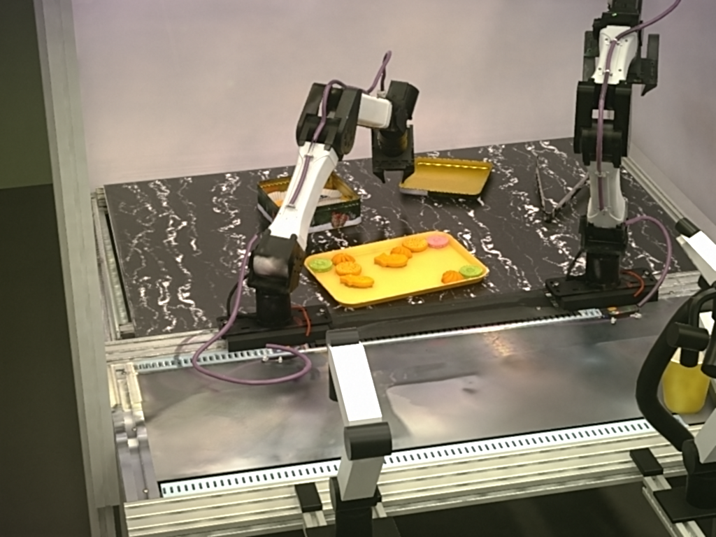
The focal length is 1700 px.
Question: Report the depth value at point column 154, row 423.
Answer: The camera sees point column 154, row 423 at a depth of 2.74 m.

Question: What is the depth value of the square box lid near column 427, row 184?
Answer: The distance from the camera to the square box lid near column 427, row 184 is 3.60 m.

Question: Compute the depth of point column 372, row 191 in camera coordinates.
Answer: In this image, the depth of point column 372, row 191 is roughly 3.58 m.

Question: Taking 7.3 m as the threshold, is point column 682, row 179 beyond it from the camera? Write 1 for yes and 0 for no.
Answer: 0

Question: how far away is point column 123, row 179 from the camera in this shot
Answer: Point column 123, row 179 has a depth from the camera of 3.69 m.

Question: How distant is the square box lid near column 427, row 184 from point column 123, row 179?
Answer: The actual distance between point column 123, row 179 and the square box lid near column 427, row 184 is close to 0.66 m.

Question: What distance is point column 646, row 77 from the camera at?
Answer: Looking through the camera, point column 646, row 77 is about 3.17 m away.

Question: What's the distance to point column 108, row 194 from the camera position?
Answer: Point column 108, row 194 lies at roughly 3.59 m from the camera.

